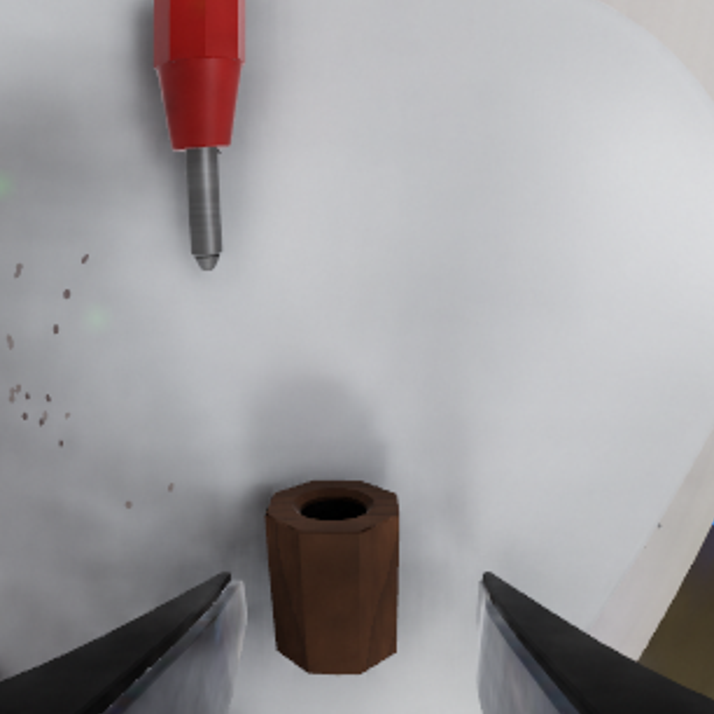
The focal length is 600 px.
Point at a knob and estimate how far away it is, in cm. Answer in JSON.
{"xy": [344, 549], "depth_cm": 8.2}
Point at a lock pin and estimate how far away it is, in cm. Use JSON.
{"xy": [185, 29], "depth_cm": 6.7}
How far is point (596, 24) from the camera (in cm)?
7.9
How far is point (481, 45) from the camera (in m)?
0.08
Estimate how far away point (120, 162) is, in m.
0.09
